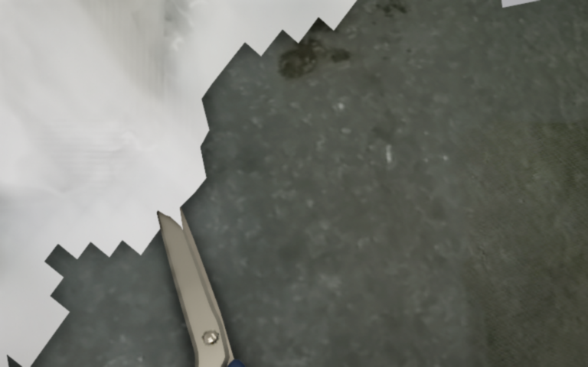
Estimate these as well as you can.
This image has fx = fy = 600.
**Camera-to-blue handled scissors located at <217, 342> range? A rough figure will do. Write numbers in words.**
Twenty-five centimetres

**Camera-to-spot at pixel <542, 209> range? A rough figure will do. Write numbers in words.**
Twenty-eight centimetres

**Camera-to-spot at pixel <9, 326> range? A rough figure will do. Write numbers in words.**
Twenty-six centimetres

**Camera-to-spot at pixel <92, 306> range? A rough figure will do. Write numbers in words.**
Twenty-six centimetres

**Camera-to-spot at pixel <276, 157> range? A rough figure will do. Write numbers in words.**
Twenty-nine centimetres

